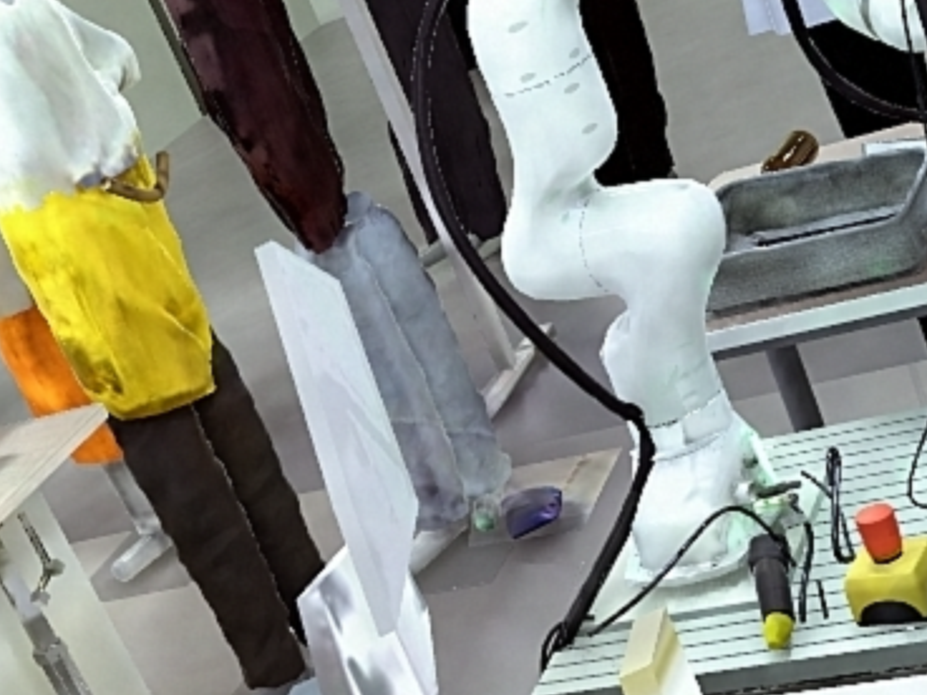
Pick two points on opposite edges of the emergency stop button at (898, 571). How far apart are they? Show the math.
True span ≈ 9.5 cm
Endpoints: (898, 523), (898, 623)
Span in the image = 623 - 523 = 100 px
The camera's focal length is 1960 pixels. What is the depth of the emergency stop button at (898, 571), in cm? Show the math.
Distance from the camera = focal length * true span / span in the image = 1960 * 9.5 / 100 = 186.2 cm
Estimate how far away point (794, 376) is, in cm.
263.7
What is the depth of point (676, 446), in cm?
207.5
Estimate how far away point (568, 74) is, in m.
1.927
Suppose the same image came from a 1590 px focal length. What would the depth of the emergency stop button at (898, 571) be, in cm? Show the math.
Distance from the camera = focal length * true span / span in the image = 1590 * 9.5 / 100 = 151.1 cm
